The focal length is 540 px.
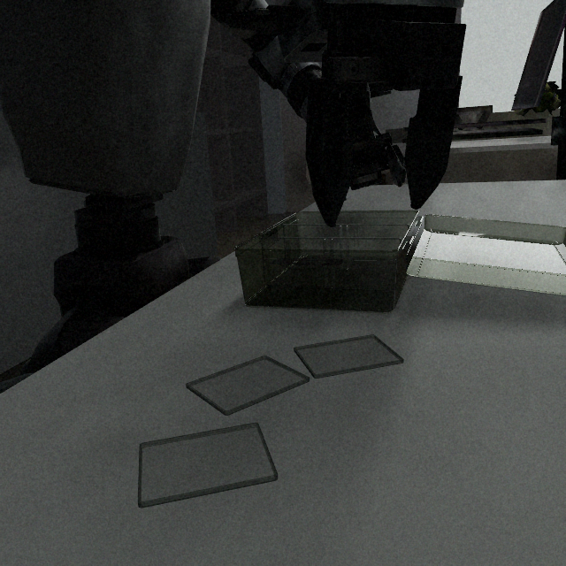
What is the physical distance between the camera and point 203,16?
0.537 metres

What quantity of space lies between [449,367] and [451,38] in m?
0.162

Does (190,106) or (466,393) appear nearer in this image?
(466,393)

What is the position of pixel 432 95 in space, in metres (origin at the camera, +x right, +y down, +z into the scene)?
(0.086, -0.108, 0.312)

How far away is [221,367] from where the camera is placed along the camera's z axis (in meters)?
0.299

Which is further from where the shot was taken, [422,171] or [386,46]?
[422,171]

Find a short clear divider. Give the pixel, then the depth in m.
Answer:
(363, 358), 0.294 m

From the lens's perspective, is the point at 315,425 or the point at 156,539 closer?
the point at 156,539

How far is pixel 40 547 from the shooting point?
17.5 cm

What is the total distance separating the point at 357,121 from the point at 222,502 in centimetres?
51.1

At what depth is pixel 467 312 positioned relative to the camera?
0.358 meters

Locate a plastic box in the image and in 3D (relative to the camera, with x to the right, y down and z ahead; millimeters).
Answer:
(442,249), at (125, -26, 425)

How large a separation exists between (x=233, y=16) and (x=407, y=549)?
0.880 feet

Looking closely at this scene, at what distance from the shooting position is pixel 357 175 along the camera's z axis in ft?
2.032

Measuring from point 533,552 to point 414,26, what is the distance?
0.699 ft

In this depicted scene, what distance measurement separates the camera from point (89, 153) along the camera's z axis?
0.480 metres

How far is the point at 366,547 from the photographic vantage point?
166 millimetres

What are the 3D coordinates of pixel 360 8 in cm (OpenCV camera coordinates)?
(3.7, -13.0, 25.7)

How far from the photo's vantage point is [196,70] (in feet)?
1.840
